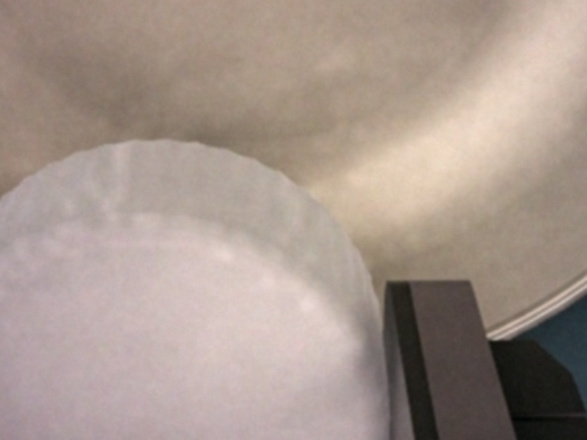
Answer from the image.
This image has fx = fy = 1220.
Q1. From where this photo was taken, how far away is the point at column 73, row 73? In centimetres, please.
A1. approx. 15.5cm

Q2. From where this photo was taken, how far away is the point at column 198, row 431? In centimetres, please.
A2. approx. 9.6cm

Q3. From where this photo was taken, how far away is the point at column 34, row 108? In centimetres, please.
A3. approx. 15.6cm

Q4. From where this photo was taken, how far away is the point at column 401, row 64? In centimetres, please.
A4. approx. 15.4cm

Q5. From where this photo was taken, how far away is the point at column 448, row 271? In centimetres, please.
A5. approx. 15.9cm

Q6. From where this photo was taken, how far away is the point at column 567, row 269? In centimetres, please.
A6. approx. 15.5cm

